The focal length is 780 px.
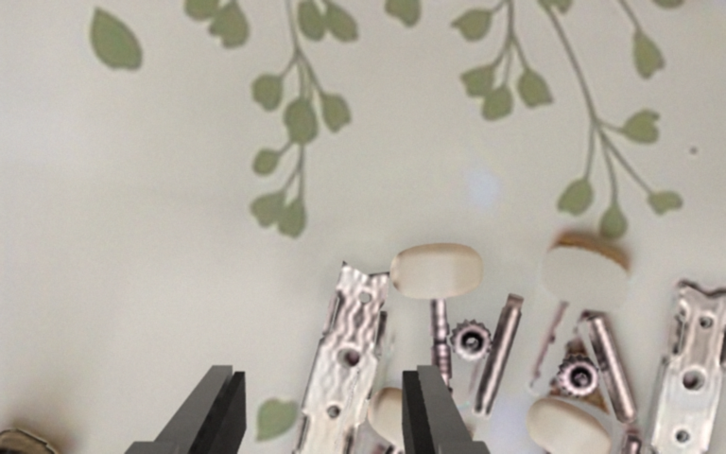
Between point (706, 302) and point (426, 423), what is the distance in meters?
0.106

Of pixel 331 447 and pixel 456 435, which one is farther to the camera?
pixel 331 447

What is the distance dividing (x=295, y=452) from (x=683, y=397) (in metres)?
0.103

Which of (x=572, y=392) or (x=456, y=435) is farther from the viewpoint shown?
(x=572, y=392)

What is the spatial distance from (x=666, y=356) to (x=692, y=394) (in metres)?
0.012

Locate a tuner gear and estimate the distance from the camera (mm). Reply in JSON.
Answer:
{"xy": [589, 382], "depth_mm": 203}

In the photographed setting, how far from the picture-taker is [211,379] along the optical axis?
0.149 m

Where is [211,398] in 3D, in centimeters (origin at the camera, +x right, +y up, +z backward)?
(-2.7, -3.1, -14.0)

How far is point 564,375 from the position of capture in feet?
0.667

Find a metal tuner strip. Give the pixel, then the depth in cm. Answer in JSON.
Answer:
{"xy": [326, 434], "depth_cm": 20.6}

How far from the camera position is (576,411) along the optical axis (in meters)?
0.204

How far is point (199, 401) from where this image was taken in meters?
0.138

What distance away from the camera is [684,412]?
0.205 meters

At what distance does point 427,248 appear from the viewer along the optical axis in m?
0.196

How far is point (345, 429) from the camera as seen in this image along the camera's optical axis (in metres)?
0.206

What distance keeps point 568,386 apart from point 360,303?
0.059 m

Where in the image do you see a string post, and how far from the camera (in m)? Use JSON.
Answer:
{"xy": [489, 375], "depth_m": 0.202}

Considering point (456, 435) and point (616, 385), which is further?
point (616, 385)

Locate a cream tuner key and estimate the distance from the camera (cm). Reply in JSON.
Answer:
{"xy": [449, 276], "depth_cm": 19.6}

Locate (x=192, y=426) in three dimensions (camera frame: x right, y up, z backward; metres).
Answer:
(-0.028, -0.032, -0.127)

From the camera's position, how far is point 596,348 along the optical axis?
0.202m
